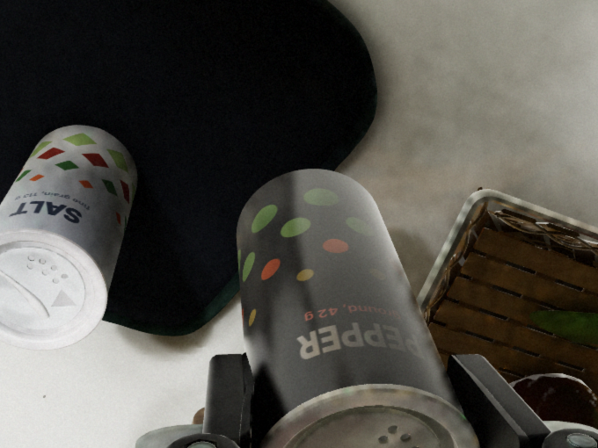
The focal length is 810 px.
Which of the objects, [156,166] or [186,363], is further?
[186,363]

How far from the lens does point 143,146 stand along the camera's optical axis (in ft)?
1.003

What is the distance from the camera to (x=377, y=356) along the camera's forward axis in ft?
0.473

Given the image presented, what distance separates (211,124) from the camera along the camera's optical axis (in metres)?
0.304

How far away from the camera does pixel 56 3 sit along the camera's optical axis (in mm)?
280

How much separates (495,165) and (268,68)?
0.361 feet

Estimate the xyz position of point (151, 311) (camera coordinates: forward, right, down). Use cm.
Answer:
(34.3, -6.3, 3.7)

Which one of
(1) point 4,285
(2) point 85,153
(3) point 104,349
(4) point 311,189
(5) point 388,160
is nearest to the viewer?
(4) point 311,189

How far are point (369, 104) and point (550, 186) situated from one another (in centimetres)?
9.2

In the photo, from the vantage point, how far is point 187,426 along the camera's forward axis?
0.450 feet

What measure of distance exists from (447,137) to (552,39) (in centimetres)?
5.6

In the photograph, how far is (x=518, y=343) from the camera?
0.374 m

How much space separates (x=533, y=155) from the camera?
1.123ft

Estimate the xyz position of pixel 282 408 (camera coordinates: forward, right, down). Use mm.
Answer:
(141, -3, 32)

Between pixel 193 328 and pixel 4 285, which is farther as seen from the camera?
pixel 193 328

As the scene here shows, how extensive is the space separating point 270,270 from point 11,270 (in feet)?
0.296

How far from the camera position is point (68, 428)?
38.5 centimetres
